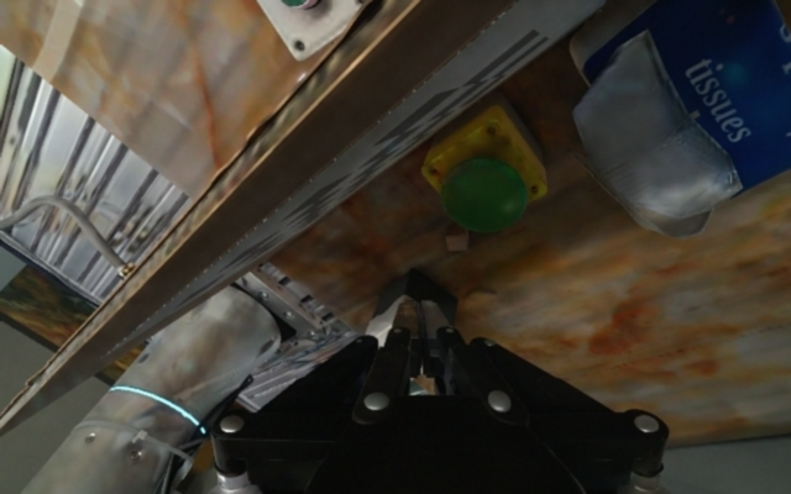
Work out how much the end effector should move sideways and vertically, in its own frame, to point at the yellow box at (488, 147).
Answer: Right by 2.2 inches, up by 3.0 inches
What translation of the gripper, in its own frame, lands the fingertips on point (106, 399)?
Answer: Left by 12.6 inches, down by 7.4 inches, forward by 6.6 inches
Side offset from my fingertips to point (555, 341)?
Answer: Right by 7.2 inches
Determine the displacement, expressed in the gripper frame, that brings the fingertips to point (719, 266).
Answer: Right by 11.5 inches, down by 1.3 inches, forward by 6.4 inches
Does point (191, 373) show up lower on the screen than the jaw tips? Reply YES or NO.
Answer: YES
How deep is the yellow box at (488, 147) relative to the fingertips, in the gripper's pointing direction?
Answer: 4.1 inches
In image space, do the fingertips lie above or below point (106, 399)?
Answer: Above
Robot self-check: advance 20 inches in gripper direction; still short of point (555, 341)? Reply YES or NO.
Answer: NO
